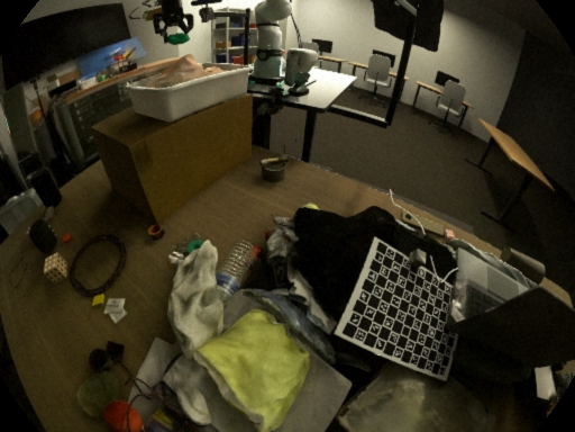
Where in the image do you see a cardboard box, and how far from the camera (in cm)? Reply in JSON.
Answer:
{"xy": [198, 145], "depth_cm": 60.2}

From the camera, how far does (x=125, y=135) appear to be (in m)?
0.446

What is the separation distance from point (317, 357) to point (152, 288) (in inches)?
15.53

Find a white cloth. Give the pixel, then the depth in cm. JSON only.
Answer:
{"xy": [195, 314], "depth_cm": 36.8}

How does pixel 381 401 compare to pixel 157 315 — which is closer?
pixel 381 401

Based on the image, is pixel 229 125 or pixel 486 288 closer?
pixel 486 288

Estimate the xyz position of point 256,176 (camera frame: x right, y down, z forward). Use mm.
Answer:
(-109, -140, 784)

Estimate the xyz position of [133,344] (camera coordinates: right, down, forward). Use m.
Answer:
(-0.328, 0.273, 0.347)

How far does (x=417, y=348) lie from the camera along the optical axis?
1.009 feet

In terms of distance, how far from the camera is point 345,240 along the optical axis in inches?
16.62

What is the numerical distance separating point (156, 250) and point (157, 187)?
0.548ft

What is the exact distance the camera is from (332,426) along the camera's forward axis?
281 mm

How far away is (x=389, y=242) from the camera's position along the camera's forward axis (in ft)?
1.394

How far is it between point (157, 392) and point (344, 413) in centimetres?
33.3

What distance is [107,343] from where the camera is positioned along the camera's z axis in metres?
0.331

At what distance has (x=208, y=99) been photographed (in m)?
0.551

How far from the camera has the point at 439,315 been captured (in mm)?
345

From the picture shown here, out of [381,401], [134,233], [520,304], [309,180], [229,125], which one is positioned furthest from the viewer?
[309,180]

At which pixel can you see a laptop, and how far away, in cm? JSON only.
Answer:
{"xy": [507, 315], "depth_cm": 19.4}

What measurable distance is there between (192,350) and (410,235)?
480 millimetres

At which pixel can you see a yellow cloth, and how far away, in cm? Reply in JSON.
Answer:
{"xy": [247, 350], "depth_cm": 32.7}

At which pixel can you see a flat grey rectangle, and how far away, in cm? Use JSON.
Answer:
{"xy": [318, 385], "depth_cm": 29.5}
